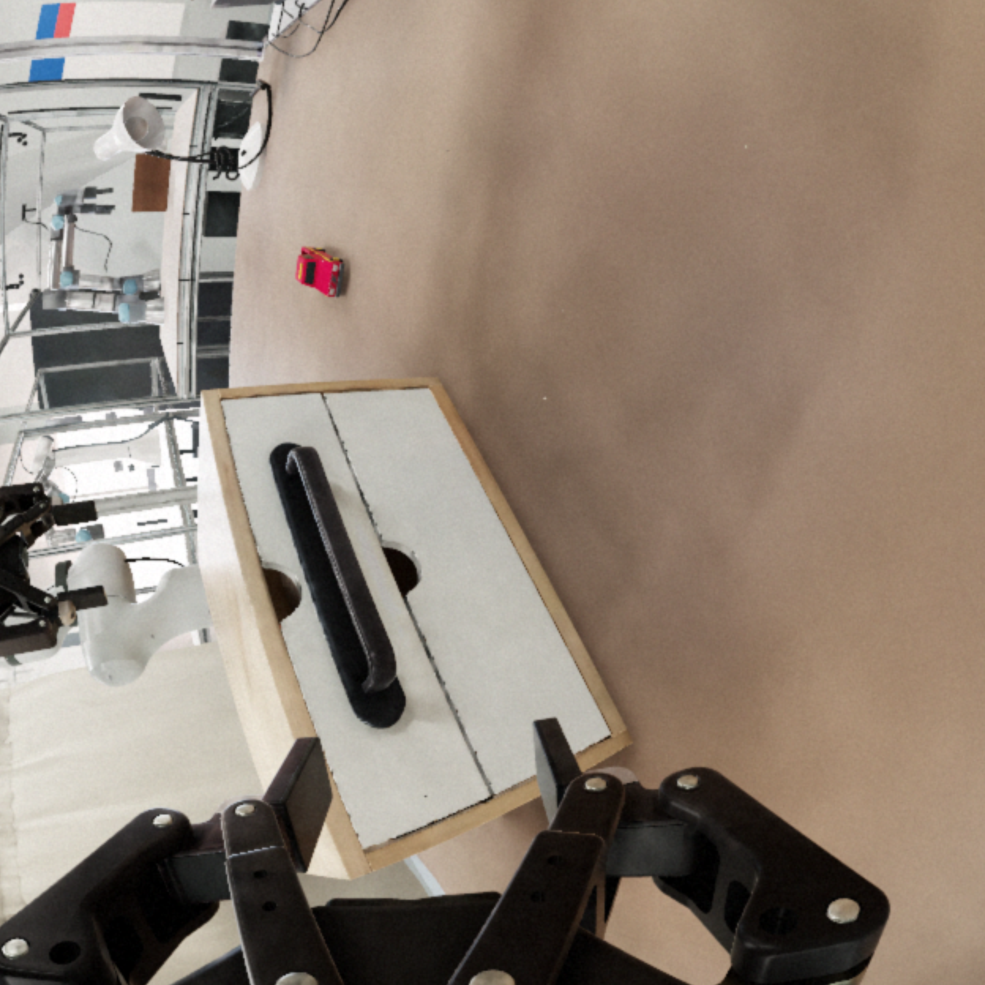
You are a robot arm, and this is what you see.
Q1. Where is point (436, 812) vertically relative to where my hand is pointing, in the wrist camera image in centimeters? Round it. Reply in plain English.
A1. Offset is 10 cm down.

Q2. Where is point (502, 796) vertically relative to where my hand is pointing, in the wrist camera image in centimeters? Round it. Reply in plain English.
A2. Offset is 10 cm down.

Q3. How far off are the gripper fingertips from point (434, 676) in centimeters? Round it. Reply in plain English.
A3. That's about 17 cm.

Q4. Compute the distance along the gripper's forward axis from the finger tips to point (436, 812). Measure in centimeters. Round it. Reply in plain English.
A4. Roughly 12 cm.

Q5. Relative to my gripper, is point (502, 796) on the left or the right? Reply in plain English.
A5. That's right.

